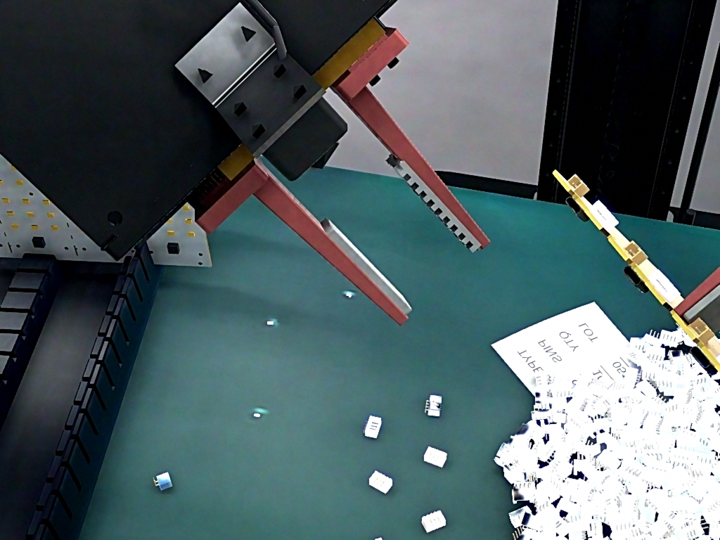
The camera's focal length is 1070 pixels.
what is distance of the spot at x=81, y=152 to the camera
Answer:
About 13 inches.
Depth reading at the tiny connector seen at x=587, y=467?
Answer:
The depth is 21 inches.
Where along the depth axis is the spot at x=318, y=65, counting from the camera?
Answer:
13 inches from the camera.
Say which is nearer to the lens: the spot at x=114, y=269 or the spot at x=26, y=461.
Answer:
The spot at x=26, y=461 is closer.
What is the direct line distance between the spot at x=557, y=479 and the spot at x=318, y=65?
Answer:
11 inches or so.
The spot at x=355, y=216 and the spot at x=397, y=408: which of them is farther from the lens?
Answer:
Probably the spot at x=355, y=216.
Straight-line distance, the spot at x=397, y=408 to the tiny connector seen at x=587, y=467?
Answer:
It's about 4 inches.
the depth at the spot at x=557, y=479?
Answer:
Approximately 21 inches.
